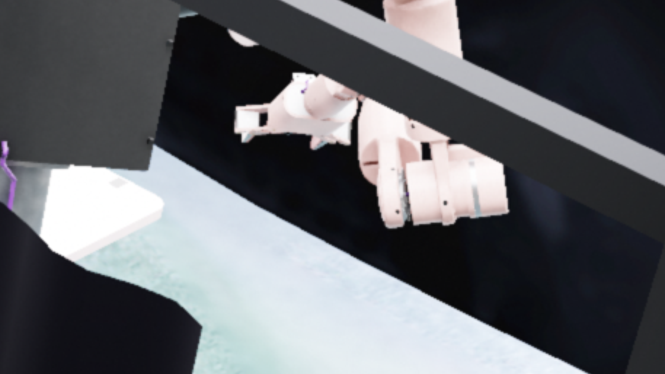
The camera sees the surface at (389, 185) at a depth of 2.87 m.
The surface at (478, 159) appears at a camera distance of 2.87 m.
The distance separating the surface at (639, 175) and the surface at (463, 136) is roughly 0.14 m.
The surface at (448, 239) is at a depth of 4.64 m.
